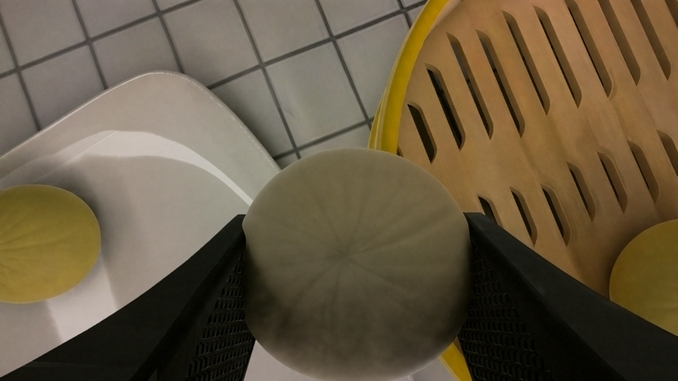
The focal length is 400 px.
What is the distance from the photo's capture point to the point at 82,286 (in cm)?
19.4

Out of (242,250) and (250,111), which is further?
(250,111)

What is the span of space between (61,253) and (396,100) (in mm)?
151

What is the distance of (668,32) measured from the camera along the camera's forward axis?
0.583 feet

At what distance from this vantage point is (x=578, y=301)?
0.057m

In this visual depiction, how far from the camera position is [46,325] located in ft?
0.632

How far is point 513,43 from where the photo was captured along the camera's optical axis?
7.03 inches

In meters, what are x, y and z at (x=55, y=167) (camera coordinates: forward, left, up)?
(0.195, 0.138, 0.011)

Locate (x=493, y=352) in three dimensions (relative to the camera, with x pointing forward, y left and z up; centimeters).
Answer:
(7.2, -2.8, -2.9)

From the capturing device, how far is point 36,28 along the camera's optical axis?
0.212 metres

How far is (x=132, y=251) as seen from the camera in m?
0.195

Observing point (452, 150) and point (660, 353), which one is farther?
point (452, 150)

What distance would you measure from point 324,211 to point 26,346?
20.3 cm

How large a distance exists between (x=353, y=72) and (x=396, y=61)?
65 mm

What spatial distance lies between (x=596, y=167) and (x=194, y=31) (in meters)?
0.204

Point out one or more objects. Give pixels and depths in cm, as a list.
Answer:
- white steamed bun (382, 234): 7.0 cm

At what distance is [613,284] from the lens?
157 millimetres
